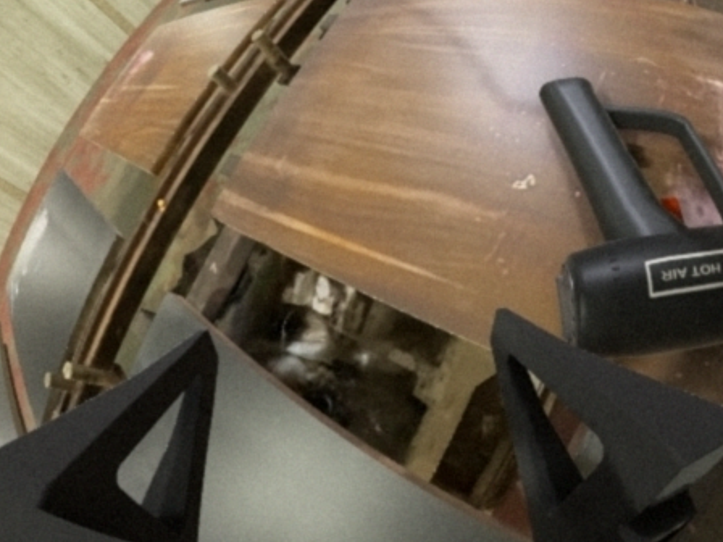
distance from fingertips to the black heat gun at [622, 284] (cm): 13.8
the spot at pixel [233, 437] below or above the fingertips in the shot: below
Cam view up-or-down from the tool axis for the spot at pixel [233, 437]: down
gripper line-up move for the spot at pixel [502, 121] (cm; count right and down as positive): [13.3, -1.9]
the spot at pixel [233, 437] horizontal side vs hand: left
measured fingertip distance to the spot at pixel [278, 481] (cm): 22.6
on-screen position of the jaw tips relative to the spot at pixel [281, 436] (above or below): above
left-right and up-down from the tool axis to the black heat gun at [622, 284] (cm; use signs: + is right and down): [13.3, 1.5]
